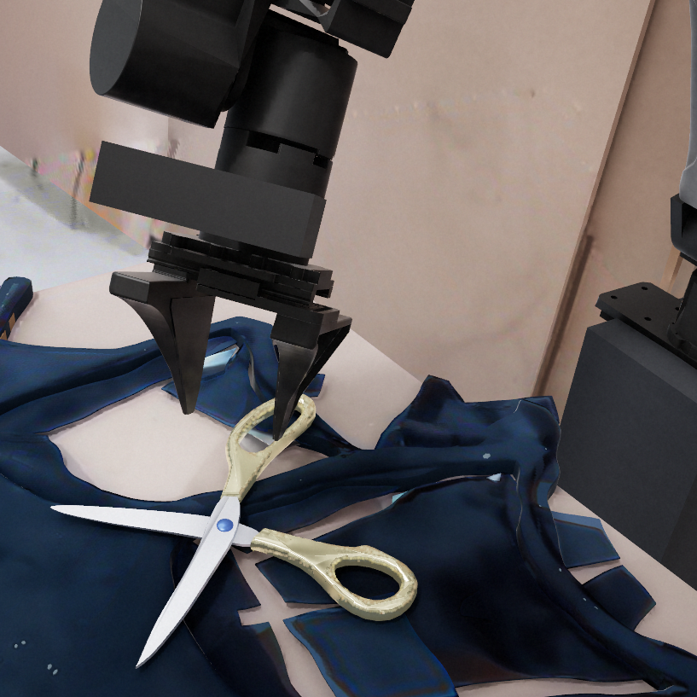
<question>Of the point at (513, 37) and the gold handled scissors seen at (302, 551), which one is farther from the camera?</question>
<answer>the point at (513, 37)</answer>
<question>what is distance of the point at (281, 521) to the camera</question>
<answer>52 centimeters</answer>
<question>Which is nearest the camera out of the point at (31, 548) and the point at (551, 317)?</question>
<answer>the point at (31, 548)</answer>
<question>Is the point at (520, 263) located more distant from the camera compared to the point at (658, 669)? Answer yes or no.</question>
<answer>yes</answer>
<question>At what distance from the camera does the point at (586, 482) appear?</question>
<answer>80 centimeters</answer>
<question>Between the gold handled scissors seen at (302, 551) and the point at (586, 482), how far is it?</question>
<answer>40 centimeters</answer>
